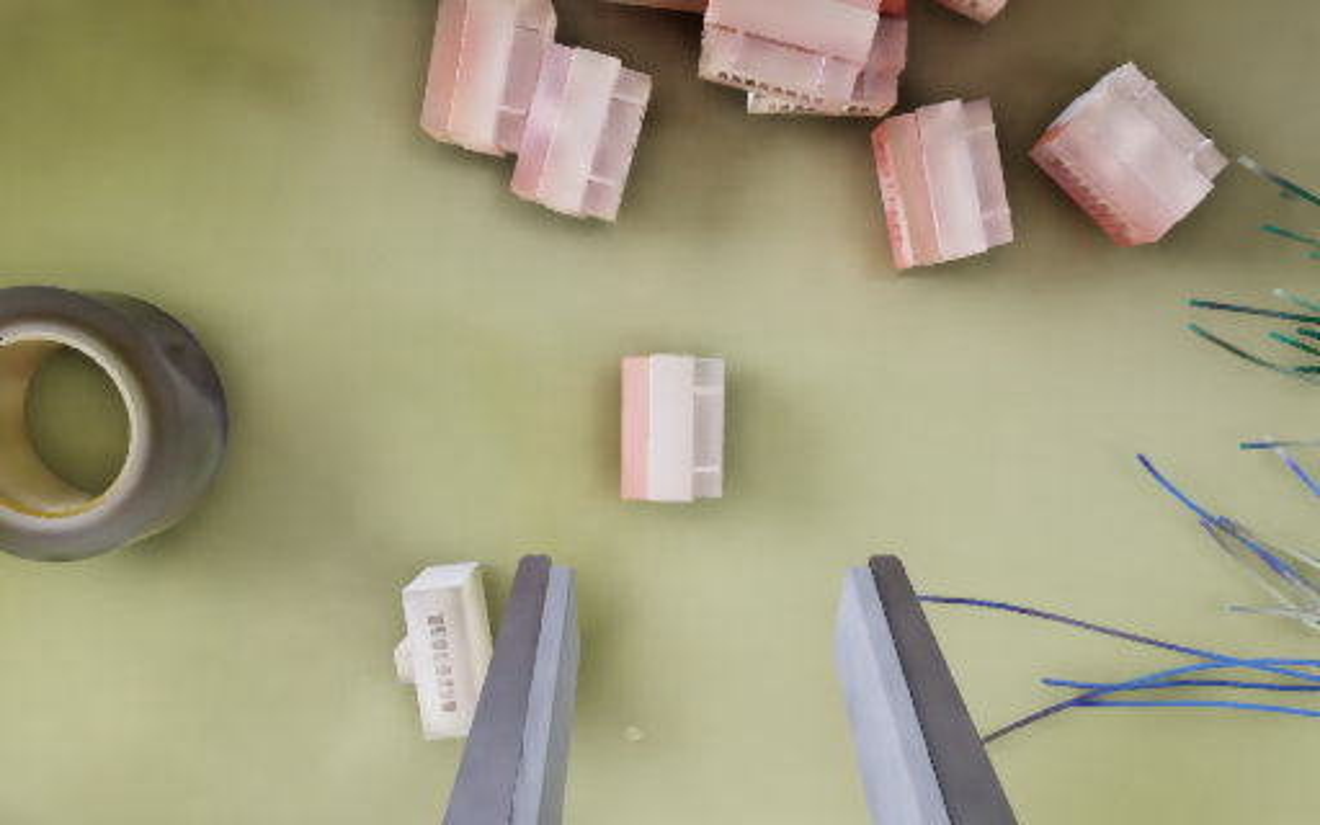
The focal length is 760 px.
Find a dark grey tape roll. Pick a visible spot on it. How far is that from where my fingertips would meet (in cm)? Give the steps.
Where the fingertips would meet: at (707, 606), depth ≈ 11.1 cm
Dark grey tape roll: at (34, 509), depth ≈ 16.3 cm
Forward = object depth - fingertip depth = 16.3 - 11.1 = 5.2 cm
Right of the fingertips ≈ -14.0 cm
Down from the fingertips ≈ -0.7 cm
Distance = √(forward² + right² + down²) = √(5.2² + (-14.0)² + (-0.7)²) = 15.0 cm
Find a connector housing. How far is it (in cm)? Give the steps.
Pixel: (576, 119)
Edge pixels: (559, 211), (603, 54)
Size in the image = √((603 - 559)² + (211 - 54)²) = 163 px
Actual size ≈ 3.2 cm
Distance from the camera = focal length × actual size / size in the image = 760 × 3.2 / 163 = 14.9 cm
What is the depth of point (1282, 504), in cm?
17.6
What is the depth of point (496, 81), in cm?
15.5
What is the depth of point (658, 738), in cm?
18.3
